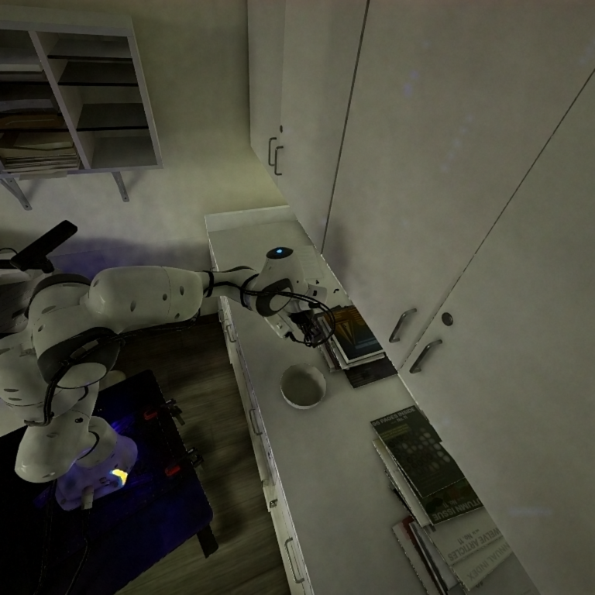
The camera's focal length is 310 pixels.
camera-to-dark magazine seen at [458, 496] distance - 35.5 in
the white bowl seen at [302, 383] distance from viewpoint - 47.0 in
point [256, 534] behind the cabinet door seen at [308, 67] (depth) - 28.7 in
point [262, 169] or point [174, 401] in front - point [174, 401]
